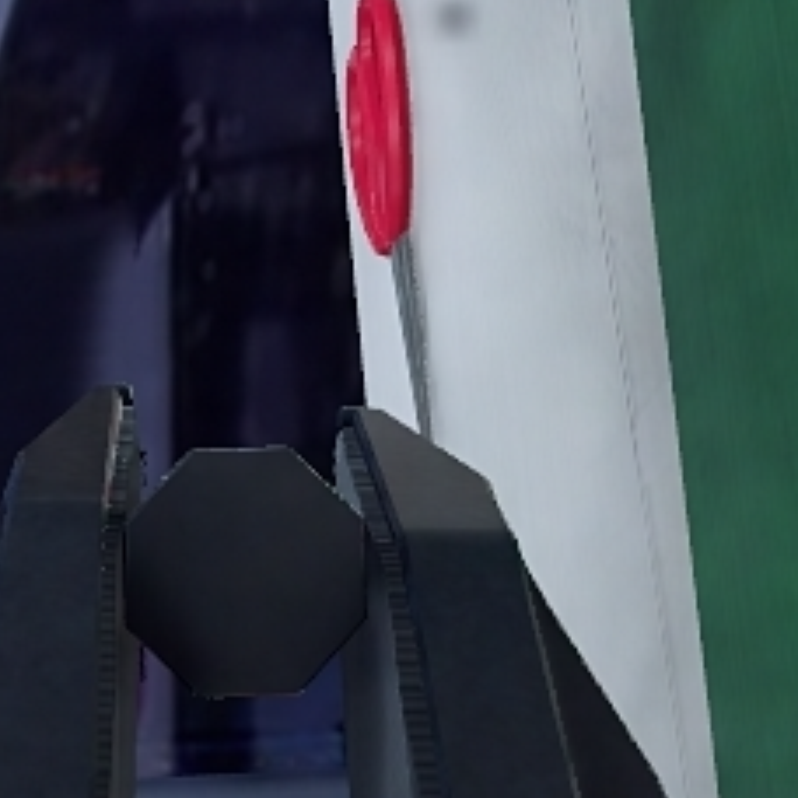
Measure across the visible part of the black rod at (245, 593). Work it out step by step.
Actual span ≈ 1.4 cm
Opposite edges: (245, 448), (245, 696)
Span in pixels = 696 - 448 = 248 px
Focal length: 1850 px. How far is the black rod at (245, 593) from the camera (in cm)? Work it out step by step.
Distance = focal length * actual span / span in pixels = 1850 * 1.4 / 248 = 10.4 cm
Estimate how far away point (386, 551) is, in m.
0.108
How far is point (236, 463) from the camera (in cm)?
10.8
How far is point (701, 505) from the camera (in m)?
0.243
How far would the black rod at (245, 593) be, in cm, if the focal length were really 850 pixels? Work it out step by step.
Distance = focal length * actual span / span in pixels = 850 * 1.4 / 248 = 4.8 cm
